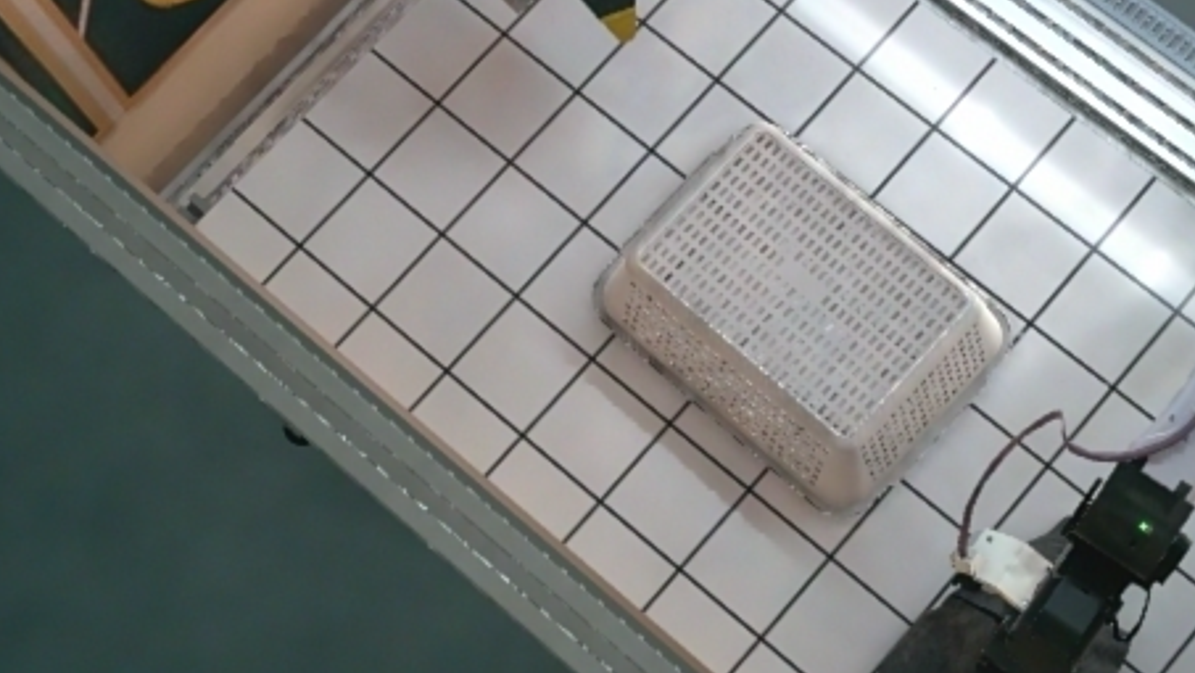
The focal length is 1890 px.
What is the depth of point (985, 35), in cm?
193.0
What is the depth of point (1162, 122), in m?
1.876
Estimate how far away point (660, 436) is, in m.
1.805
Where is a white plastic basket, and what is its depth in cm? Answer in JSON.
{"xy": [840, 468], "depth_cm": 171.9}
